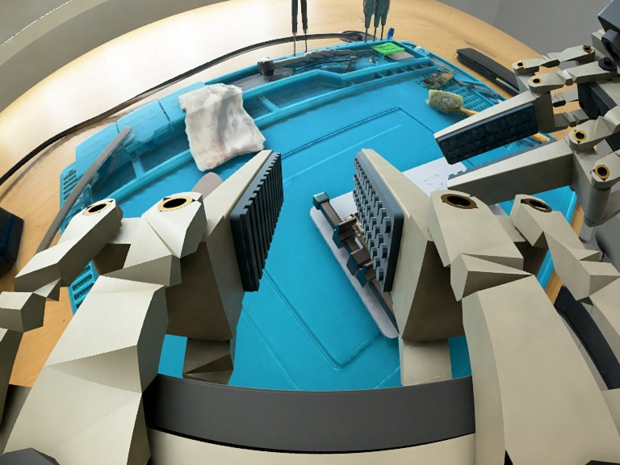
- camera range to the black cable @ 59,135 (cm): 19.0
- camera range to the bright green block @ 386,48 (cm): 27.2
- camera range to the tweezers @ 53,231 (cm): 12.6
- camera range to the toothbrush @ 438,98 (cm): 20.7
- camera range to the white cloth @ 237,135 (cm): 17.5
- camera range to the spot at pixel 249,163 (cm): 8.0
- measured depth of the spot at pixel 335,286 (cm): 13.0
- depth reading for the spot at pixel 566,176 (cm): 7.6
